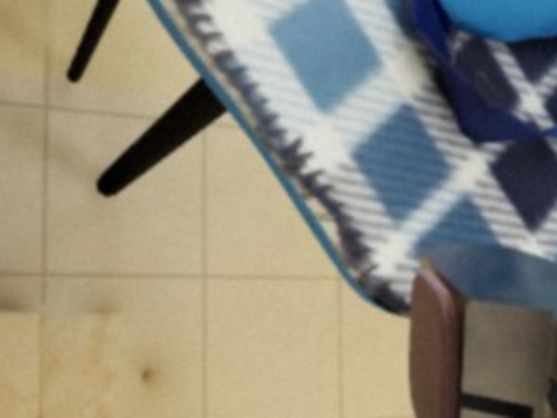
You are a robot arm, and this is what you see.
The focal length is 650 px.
- How far away does point (344,102) sit from the point where this was shot? (Unit: centimetres) Digits only.
= 33.5
- Where along the depth axis is point (338,68), counting from the camera? (Unit: centimetres) Digits only.
= 33.7
- What's the camera depth reading for point (466,87)? (Unit: centimetres) Digits only.
= 33.8
- Point (312,130): more than 20cm from the lens or not? Reply YES or NO.
= YES
- Let me check the distance from point (466,87) to point (338,68). (Unit: centimetres) Digits only.
= 6.4
- How far back from the lens is point (434,328)? (Unit: centimetres) Digits only.
= 11.2
- More than 57cm between the camera and point (248,68)? Reply YES or NO.
= NO
